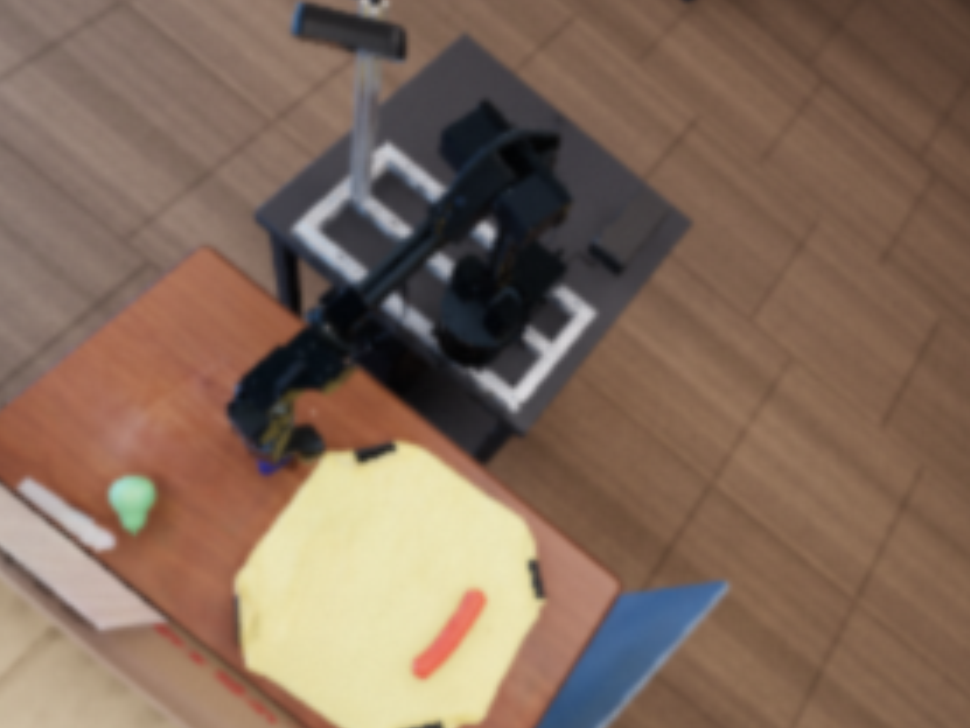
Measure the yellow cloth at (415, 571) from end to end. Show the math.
Actual size ≈ 29.4 cm
Opposite edges: (312, 710), (476, 489)
Size in pixels = √((476 − 312)² + (710 − 489)²) = 275 px
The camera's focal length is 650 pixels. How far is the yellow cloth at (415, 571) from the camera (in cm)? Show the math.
Distance = focal length × actual size ÷ size in pixels = 650 × 29.4 ÷ 275 = 69.5 cm
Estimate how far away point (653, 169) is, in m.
1.97
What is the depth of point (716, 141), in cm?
205.2
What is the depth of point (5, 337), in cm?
143.5
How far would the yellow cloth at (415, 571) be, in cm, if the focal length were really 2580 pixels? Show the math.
Distance = focal length × actual size ÷ size in pixels = 2580 × 29.4 ÷ 275 = 275.8 cm
